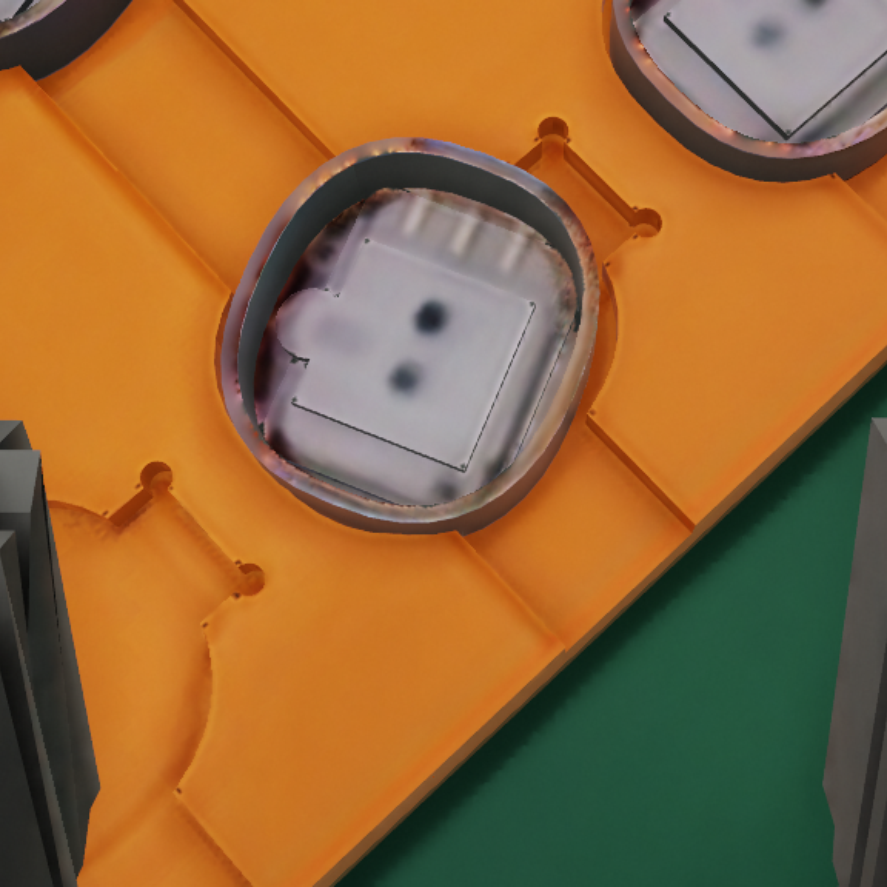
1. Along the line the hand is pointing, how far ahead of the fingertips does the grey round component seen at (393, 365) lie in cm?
4.4 centimetres
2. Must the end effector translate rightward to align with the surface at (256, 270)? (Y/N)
N
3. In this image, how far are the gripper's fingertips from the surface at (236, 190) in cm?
6.1 centimetres
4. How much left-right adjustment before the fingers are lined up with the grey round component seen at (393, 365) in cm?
left by 0.7 centimetres
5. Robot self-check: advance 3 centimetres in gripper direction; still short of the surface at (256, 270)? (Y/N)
Y
